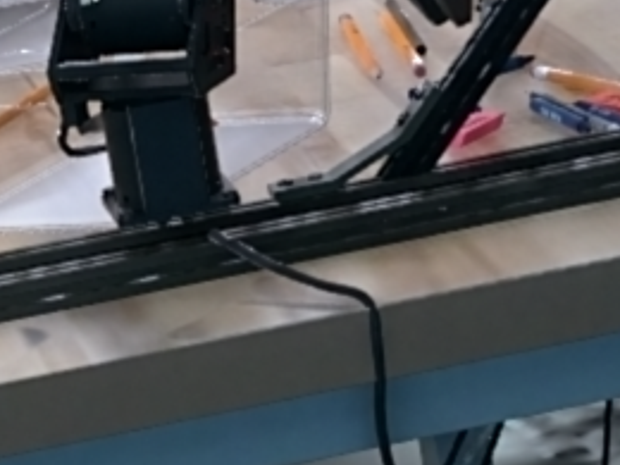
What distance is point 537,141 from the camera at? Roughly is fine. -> ~3.3 m
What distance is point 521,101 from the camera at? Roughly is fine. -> ~3.4 m
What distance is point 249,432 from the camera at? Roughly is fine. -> ~3.0 m
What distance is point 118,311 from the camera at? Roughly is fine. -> ~3.1 m
